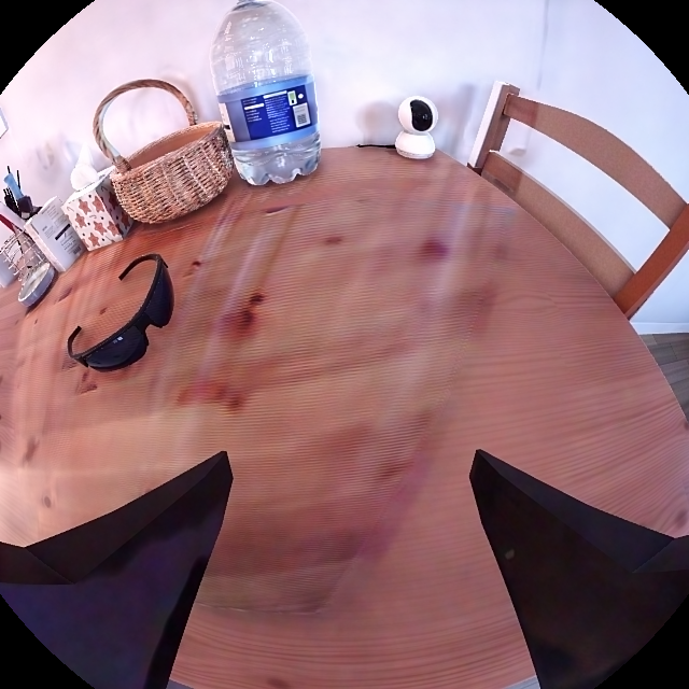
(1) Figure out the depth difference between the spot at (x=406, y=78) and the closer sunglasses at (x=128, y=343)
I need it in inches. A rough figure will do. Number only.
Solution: 6
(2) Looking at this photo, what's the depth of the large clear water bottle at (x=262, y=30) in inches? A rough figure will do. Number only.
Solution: 8
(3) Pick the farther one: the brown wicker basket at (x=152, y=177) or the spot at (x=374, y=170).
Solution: spot at (x=374, y=170)
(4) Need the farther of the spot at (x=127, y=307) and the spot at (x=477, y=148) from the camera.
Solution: spot at (x=477, y=148)
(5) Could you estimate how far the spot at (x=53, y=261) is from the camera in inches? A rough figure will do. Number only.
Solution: 13
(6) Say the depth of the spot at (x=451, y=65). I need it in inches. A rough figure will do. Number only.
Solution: 13
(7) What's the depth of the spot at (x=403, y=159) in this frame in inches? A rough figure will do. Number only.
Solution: 18
